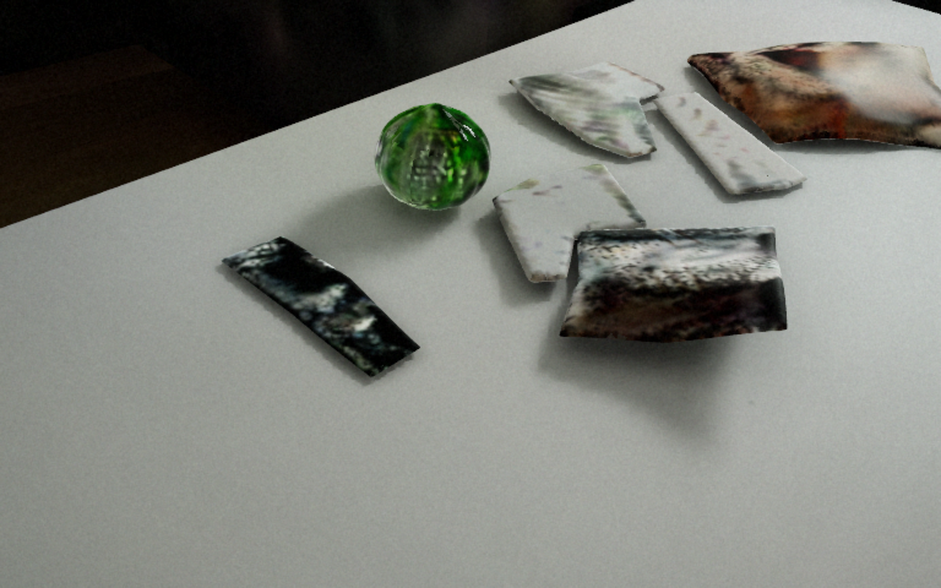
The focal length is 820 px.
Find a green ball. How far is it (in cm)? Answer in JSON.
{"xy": [442, 177], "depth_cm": 42.5}
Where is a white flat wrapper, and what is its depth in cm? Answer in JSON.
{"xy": [596, 93], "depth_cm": 56.8}
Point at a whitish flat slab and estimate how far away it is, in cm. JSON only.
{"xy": [564, 199], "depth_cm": 45.9}
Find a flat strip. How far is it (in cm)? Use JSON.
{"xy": [349, 333], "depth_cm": 36.1}
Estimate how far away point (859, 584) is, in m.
0.28
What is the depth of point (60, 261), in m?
0.39
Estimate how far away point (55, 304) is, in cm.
36.8
